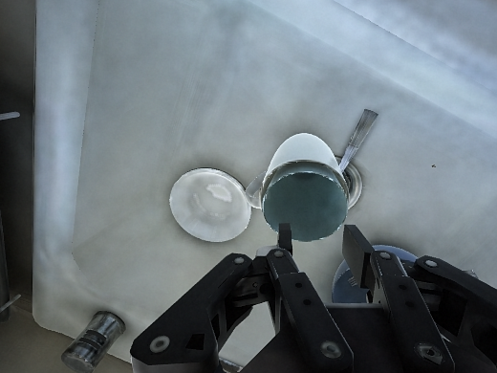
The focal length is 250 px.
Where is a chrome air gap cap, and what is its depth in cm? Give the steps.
Pixel: (82, 347)
Endpoints: (81, 332), (106, 352)
Span in pixels = √((106 - 81)² + (352 - 332)²) = 32 px
True span ≈ 3.9 cm
Depth = focal length · true span / span in pixels = 250 · 3.9 / 32 = 30.5 cm
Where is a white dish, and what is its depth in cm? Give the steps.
Pixel: (209, 191)
Endpoints: (173, 185), (248, 223)
Span in pixels = √((248 - 173)² + (223 - 185)²) = 84 px
True span ≈ 13.7 cm
Depth = focal length · true span / span in pixels = 250 · 13.7 / 84 = 40.8 cm
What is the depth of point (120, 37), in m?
0.213
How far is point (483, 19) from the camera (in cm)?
14.4
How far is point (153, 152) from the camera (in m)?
0.359
